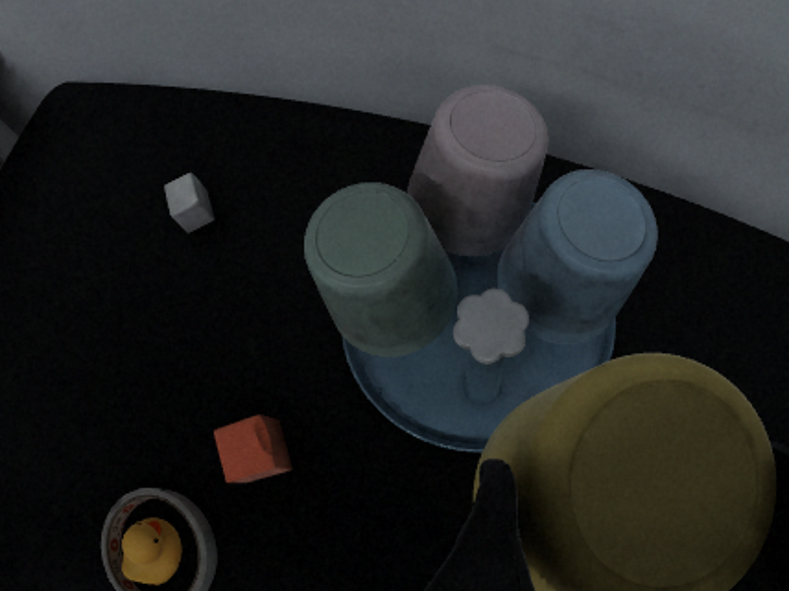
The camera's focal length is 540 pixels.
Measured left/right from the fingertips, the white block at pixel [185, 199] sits twenty-four centimetres to the left.
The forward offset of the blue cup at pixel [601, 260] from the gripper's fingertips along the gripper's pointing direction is thirteen centimetres.
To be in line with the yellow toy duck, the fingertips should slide twenty-five centimetres to the left.
